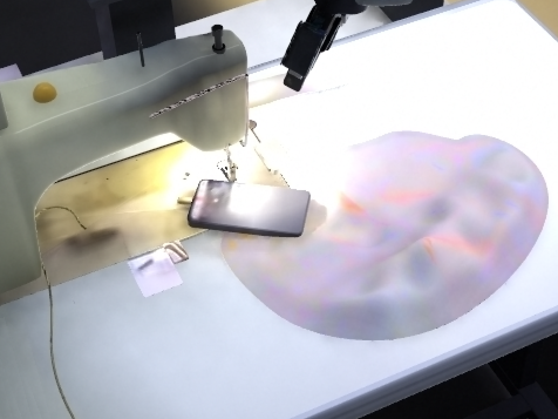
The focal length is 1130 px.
**Question:** Report the depth value at the spot at pixel (182, 364).
**Answer:** 1.31 metres

**Question:** depth from camera for the spot at pixel (239, 362)
**Answer:** 1.31 metres

**Question:** How much farther than the spot at pixel (531, 251) is the spot at pixel (530, 1) from the camera?
**Answer:** 1.58 metres

**Question:** Could you tell me how far apart the spot at pixel (530, 1) and the spot at pixel (182, 364) really are?
**Answer:** 1.99 metres

**Question:** In this picture, how far from the camera is the spot at pixel (238, 59)?
**Answer:** 1.35 metres

